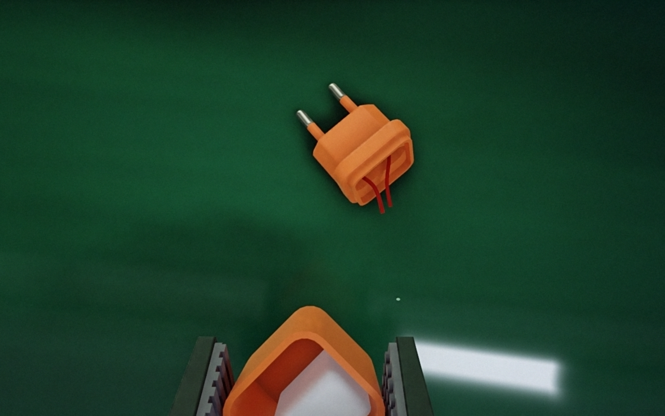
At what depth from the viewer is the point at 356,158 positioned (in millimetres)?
158

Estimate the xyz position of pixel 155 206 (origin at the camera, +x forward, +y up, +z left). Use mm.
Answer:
(189, 1, 76)

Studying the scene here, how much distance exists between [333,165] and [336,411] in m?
0.090

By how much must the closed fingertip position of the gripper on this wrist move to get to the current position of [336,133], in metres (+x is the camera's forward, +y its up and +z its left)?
(0.048, 0.074, -0.009)

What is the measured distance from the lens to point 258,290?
189mm

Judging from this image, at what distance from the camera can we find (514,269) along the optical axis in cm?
19.0

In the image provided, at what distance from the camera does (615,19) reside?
191mm

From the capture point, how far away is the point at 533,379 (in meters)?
0.190

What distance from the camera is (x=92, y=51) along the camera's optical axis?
18.9 cm

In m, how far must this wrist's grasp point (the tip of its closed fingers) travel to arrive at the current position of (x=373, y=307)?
0.069

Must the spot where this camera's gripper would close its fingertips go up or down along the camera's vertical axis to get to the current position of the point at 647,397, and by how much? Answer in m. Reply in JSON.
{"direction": "down", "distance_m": 0.037}

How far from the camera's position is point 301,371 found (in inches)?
5.51

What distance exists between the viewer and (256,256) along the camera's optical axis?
18.9 centimetres

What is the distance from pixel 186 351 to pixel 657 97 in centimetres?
23.1

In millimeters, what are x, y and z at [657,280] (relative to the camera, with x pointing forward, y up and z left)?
(191, -31, -141)

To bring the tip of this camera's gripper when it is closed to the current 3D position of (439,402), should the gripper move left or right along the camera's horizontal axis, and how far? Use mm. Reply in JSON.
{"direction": "right", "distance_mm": 53}

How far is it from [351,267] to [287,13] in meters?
0.112

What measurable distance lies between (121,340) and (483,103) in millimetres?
185

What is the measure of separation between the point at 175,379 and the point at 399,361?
117 mm

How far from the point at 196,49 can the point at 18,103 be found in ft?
0.259

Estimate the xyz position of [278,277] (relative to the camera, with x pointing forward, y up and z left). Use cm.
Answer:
(18.9, -3.0, 2.3)

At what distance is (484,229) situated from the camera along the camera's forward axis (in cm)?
19.0
